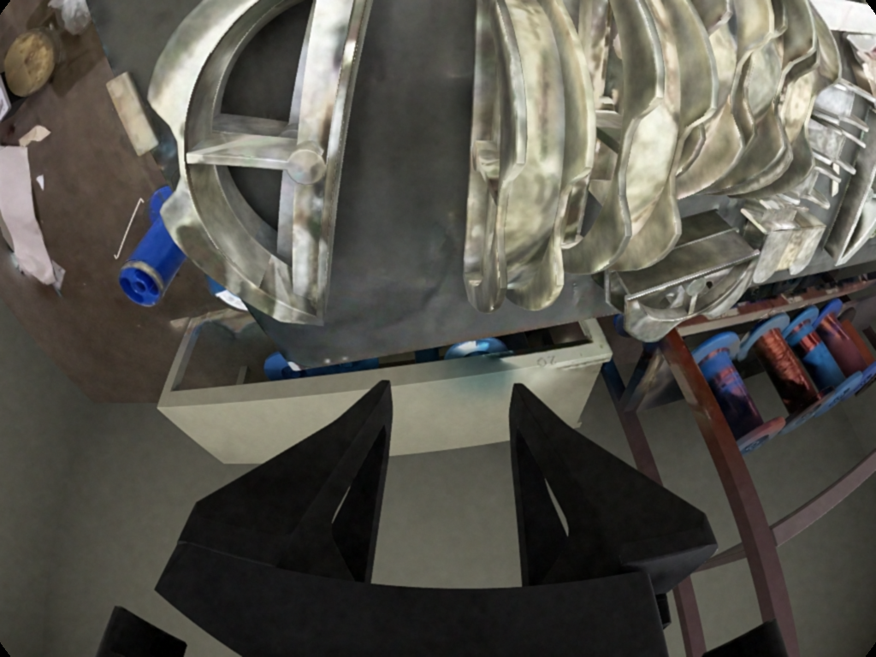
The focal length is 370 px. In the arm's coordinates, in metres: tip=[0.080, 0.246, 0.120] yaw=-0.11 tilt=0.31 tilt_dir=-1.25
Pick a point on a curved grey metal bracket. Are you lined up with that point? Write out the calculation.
Curved grey metal bracket: at (546, 160)
Where the gripper would land: (422, 195)
Offset right in the image ≈ 0.044 m
Offset up in the image ≈ 0.051 m
Image right, in the arm's axes = (cos(yaw), sin(yaw)) = (cos(-0.11), sin(-0.11)) = (0.994, -0.110)
Image up, in the arm's axes = (-sin(yaw), cos(yaw)) = (0.110, 0.994)
Move = offset right × image right + offset up × image up = 0.044 × (0.994, -0.110) + 0.051 × (0.110, 0.994) = (0.049, 0.046) m
Goal = tip + move = (0.080, 0.246) + (0.049, 0.046) = (0.129, 0.292) m
Distance to move = √(0.049² + 0.046²) = 0.067 m
Lined up (within 0.02 m)? 0.067 ≥ 0.02, so no
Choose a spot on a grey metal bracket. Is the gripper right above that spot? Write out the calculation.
Grey metal bracket: at (648, 299)
Where the gripper would land: (422, 195)
Offset right in the image ≈ 0.148 m
Offset up in the image ≈ -0.051 m
Image right, in the arm's axes = (cos(yaw), sin(yaw)) = (cos(-0.11), sin(-0.11)) = (0.994, -0.110)
Image up, in the arm's axes = (-sin(yaw), cos(yaw)) = (0.110, 0.994)
Move = offset right × image right + offset up × image up = 0.148 × (0.994, -0.110) + (-0.051) × (0.110, 0.994) = (0.142, -0.067) m
Goal = tip + move = (0.080, 0.246) + (0.142, -0.067) = (0.222, 0.179) m
Distance to move = √(0.142² + (-0.067)²) = 0.157 m
Lined up (within 0.02 m)? 0.157 ≥ 0.02, so no
